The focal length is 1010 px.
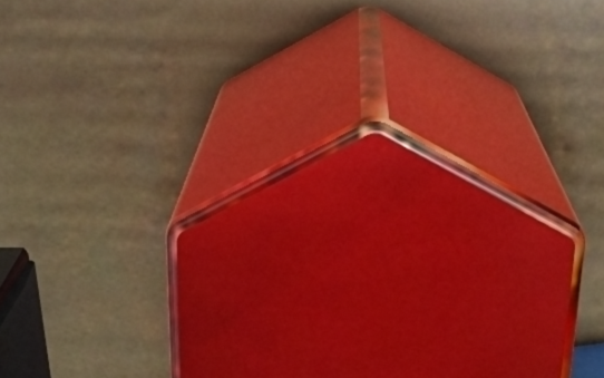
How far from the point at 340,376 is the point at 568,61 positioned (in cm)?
5.2

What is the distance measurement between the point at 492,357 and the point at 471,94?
3.0 centimetres

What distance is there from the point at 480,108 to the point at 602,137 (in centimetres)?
2.9

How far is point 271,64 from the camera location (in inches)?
4.66

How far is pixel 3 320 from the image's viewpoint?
0.073 metres

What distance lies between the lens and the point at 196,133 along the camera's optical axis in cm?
12.7

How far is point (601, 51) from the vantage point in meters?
0.121

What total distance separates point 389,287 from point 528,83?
0.148 feet

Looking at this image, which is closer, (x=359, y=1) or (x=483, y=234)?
(x=483, y=234)

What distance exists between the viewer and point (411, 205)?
0.280ft

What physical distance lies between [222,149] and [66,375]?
59 mm

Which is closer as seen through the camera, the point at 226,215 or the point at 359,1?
the point at 226,215

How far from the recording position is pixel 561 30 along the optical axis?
12.0 cm

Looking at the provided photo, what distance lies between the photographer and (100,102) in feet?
0.414

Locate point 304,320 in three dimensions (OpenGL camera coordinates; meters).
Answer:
(0.000, -0.012, -0.090)

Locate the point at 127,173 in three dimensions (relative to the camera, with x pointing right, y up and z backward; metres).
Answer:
(-0.022, 0.002, -0.130)

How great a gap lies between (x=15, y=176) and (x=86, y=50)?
20mm

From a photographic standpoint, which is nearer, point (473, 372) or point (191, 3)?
point (473, 372)

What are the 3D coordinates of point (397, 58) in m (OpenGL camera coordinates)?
(0.010, 0.013, -0.103)

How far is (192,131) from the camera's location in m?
0.127

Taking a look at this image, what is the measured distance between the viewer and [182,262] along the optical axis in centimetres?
8.8
